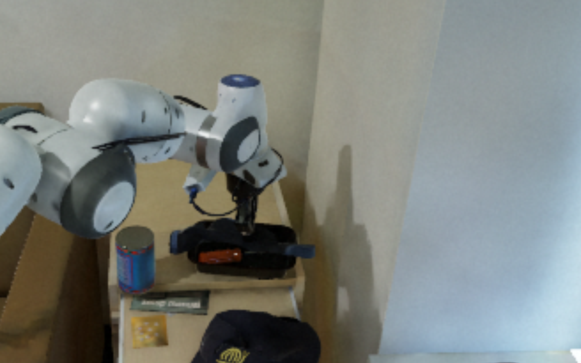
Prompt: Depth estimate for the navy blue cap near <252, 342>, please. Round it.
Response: ~5 feet.

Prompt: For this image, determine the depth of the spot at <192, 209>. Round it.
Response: ~6 feet.

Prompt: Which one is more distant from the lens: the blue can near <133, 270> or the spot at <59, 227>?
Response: The spot at <59, 227>.

